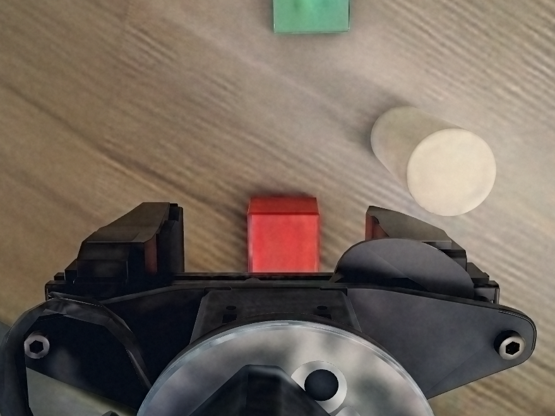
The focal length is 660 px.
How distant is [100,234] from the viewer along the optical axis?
147 mm

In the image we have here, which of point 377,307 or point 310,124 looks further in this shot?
point 310,124

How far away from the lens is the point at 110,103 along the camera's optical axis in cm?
29.9

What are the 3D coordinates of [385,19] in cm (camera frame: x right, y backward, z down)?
(4.7, -28.9, -8.2)

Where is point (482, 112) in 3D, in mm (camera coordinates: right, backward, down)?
(92, -298, -43)

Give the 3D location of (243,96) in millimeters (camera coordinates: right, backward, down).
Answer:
(-15, -297, -50)

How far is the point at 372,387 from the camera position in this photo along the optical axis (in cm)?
8.0

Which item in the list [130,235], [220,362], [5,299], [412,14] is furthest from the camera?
[5,299]

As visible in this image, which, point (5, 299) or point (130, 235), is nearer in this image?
point (130, 235)

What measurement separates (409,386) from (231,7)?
0.238 meters

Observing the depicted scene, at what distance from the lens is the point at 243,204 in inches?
12.16

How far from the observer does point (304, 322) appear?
79 millimetres

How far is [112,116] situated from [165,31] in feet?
0.150

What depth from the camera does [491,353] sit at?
5.03 inches

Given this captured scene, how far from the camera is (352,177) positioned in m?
0.306

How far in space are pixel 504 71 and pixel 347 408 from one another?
0.248 m

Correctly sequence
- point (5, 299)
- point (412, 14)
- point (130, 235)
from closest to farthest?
point (130, 235) < point (412, 14) < point (5, 299)

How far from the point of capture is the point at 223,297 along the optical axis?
120 millimetres

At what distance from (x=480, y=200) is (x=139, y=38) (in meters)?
0.166

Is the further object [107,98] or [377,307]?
[107,98]

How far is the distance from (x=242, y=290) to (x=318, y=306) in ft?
0.053

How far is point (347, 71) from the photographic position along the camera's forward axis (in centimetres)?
29.4
